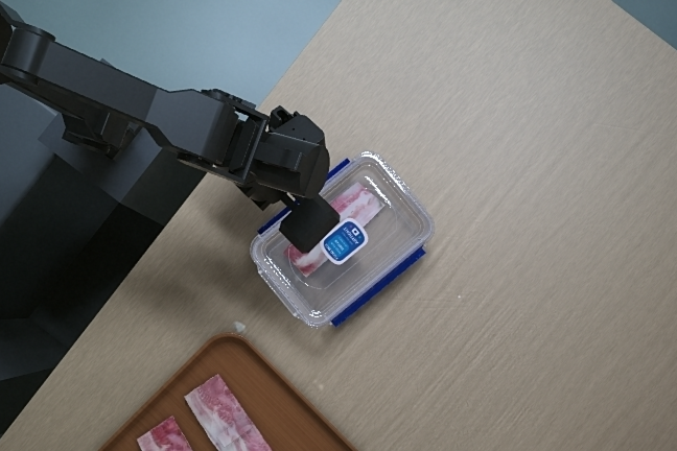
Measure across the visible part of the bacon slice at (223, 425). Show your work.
Physical span ≈ 5.6 cm
Edge pixels: (208, 437), (244, 412)
Span in pixels = √((244 - 208)² + (437 - 412)²) = 44 px
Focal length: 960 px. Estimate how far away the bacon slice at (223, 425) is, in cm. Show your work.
Distance from the camera = focal length · physical span / span in pixels = 960 · 5.6 / 44 = 122.2 cm
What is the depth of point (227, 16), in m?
2.050
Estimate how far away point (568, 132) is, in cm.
128.9
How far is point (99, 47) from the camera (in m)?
2.041
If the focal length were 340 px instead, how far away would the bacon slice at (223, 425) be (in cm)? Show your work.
Distance from the camera = focal length · physical span / span in pixels = 340 · 5.6 / 44 = 43.3 cm
